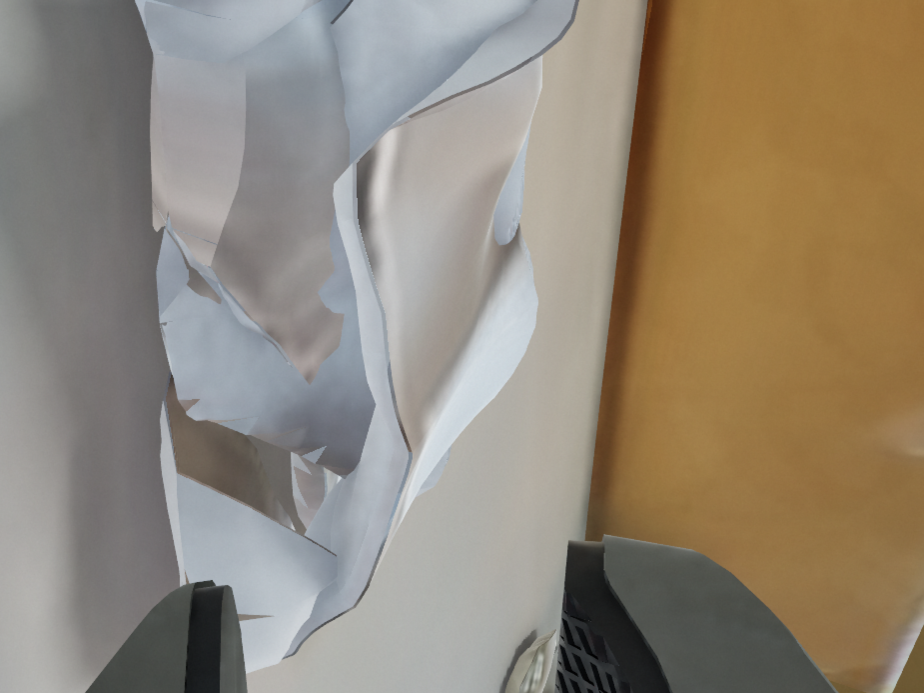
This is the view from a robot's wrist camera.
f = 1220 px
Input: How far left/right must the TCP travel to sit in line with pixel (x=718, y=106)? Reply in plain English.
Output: Roughly 6.7 centimetres to the right for pixel (x=718, y=106).
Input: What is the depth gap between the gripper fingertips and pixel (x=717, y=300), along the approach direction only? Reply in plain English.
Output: Still 18.5 centimetres.
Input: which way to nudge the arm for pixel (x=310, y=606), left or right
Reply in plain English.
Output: Left, as far as I can tell.
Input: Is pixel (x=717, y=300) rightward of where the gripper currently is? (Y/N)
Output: Y.
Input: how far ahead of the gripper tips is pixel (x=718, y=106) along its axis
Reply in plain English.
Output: 19.5 centimetres forward.
